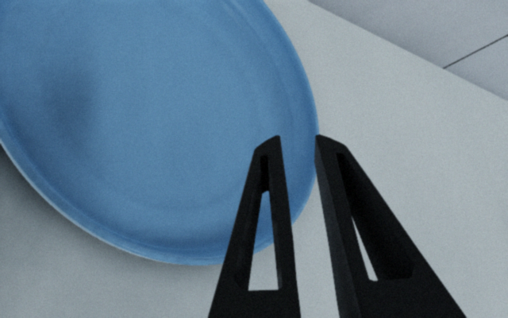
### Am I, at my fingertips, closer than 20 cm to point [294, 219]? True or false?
True.

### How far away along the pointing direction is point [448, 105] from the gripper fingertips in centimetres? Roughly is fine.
34

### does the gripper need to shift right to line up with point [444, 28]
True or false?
True.

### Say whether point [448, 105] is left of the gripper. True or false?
False.

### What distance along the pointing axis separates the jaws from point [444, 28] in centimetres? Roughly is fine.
35

